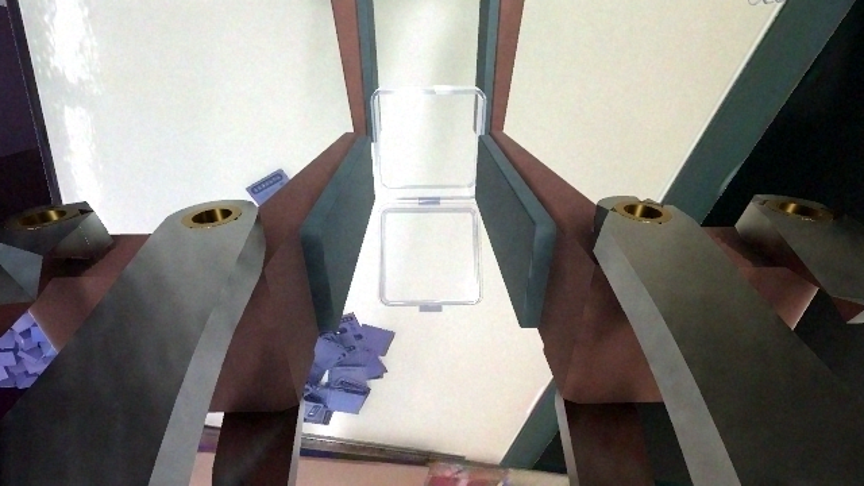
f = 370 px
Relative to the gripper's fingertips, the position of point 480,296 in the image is lower.
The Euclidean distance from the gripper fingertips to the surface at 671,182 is 246 mm.
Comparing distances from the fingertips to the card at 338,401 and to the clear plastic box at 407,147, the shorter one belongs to the clear plastic box.
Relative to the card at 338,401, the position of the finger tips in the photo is higher.
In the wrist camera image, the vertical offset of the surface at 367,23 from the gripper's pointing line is 38 mm up.
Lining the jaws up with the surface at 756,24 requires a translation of 205 mm right and 42 mm up.
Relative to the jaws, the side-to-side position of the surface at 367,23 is 17 mm left.
